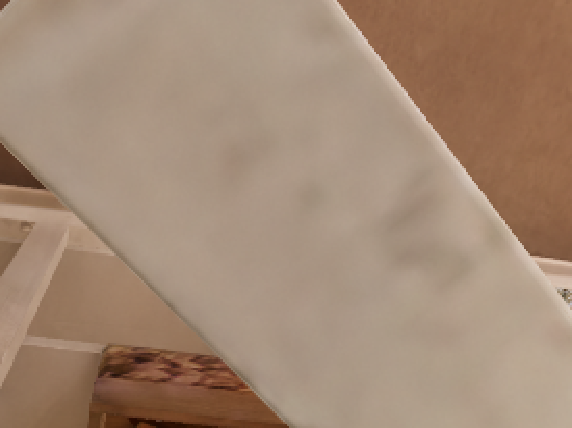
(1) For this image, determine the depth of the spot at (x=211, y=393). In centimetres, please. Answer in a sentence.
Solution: The estimated depth of the spot at (x=211, y=393) from the camera is 59.3 centimetres.
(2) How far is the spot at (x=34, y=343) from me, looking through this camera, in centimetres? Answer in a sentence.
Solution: Seen from the camera, the spot at (x=34, y=343) lies at a depth of 64.7 centimetres.
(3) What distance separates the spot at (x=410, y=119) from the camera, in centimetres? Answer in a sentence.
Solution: The spot at (x=410, y=119) has a depth from the camera of 5.5 centimetres.
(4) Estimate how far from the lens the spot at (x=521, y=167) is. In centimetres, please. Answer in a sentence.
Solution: The distance between the lens and the spot at (x=521, y=167) is 109.5 centimetres.
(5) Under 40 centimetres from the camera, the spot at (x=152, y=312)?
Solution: no
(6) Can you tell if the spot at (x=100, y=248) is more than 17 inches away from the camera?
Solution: yes
